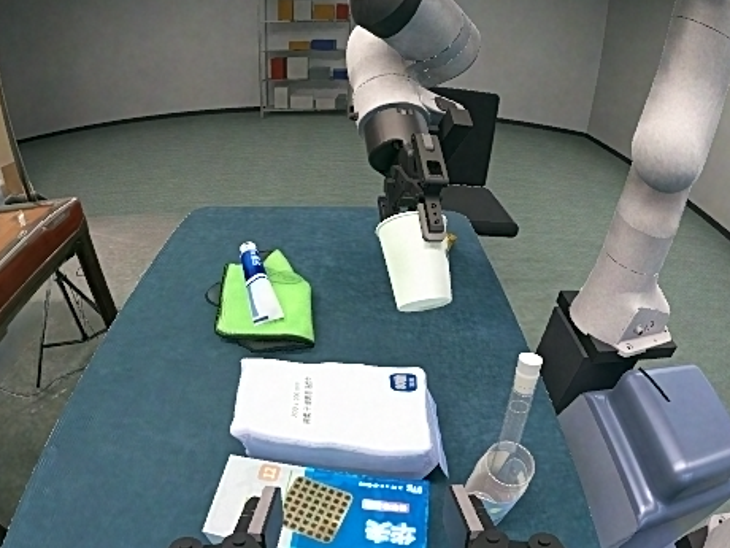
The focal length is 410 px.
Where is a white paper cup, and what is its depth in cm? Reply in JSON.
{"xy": [402, 250], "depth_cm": 38.0}
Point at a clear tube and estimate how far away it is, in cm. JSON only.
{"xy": [524, 399], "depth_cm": 30.9}
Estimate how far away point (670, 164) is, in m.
0.37
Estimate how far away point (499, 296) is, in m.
0.73
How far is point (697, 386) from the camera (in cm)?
49.7
